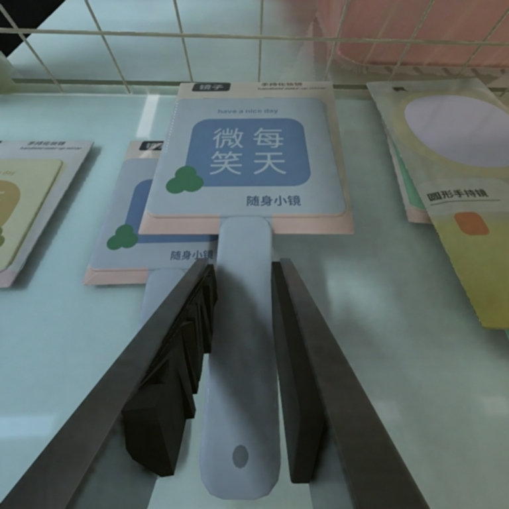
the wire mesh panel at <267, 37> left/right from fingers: right: 14 millimetres
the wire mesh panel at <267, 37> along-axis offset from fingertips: 153 millimetres
